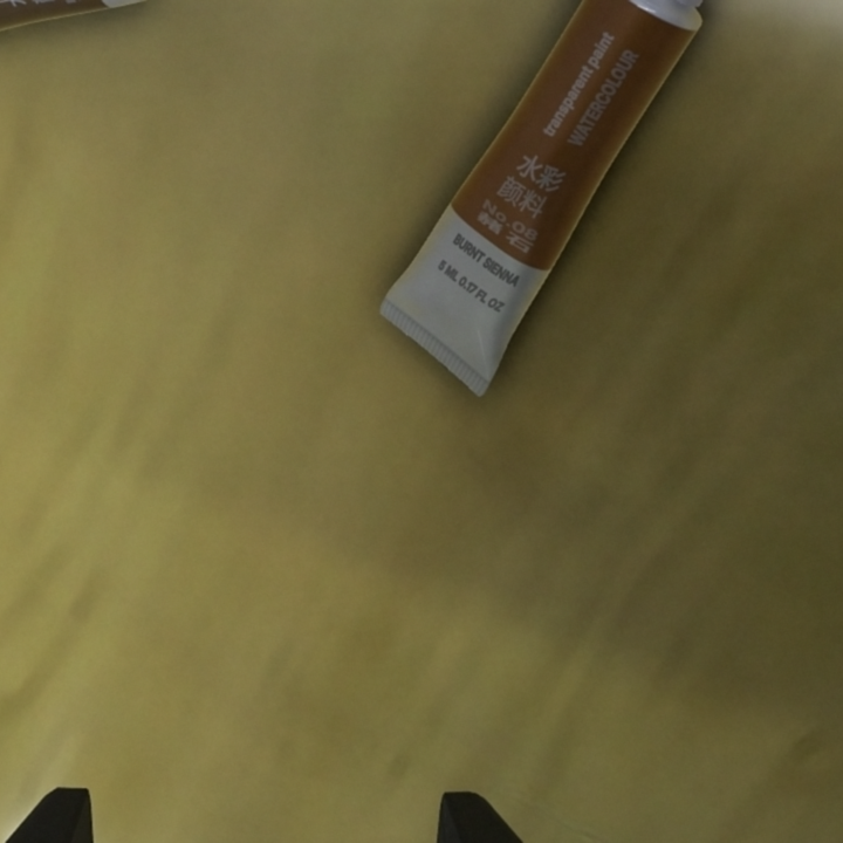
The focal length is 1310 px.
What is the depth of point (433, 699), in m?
0.203
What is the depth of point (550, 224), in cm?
15.6
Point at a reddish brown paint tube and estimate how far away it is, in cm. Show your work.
Location: (475, 303)
Opposite edges: (490, 145), (588, 203)
Apparent size = sqrt((588 - 490)^2 + (203 - 145)^2) = 114 px
Actual size: about 1.4 cm
Depth = focal length * actual size / apparent size = 1310 * 1.4 / 114 = 16.1 cm
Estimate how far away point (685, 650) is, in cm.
18.3
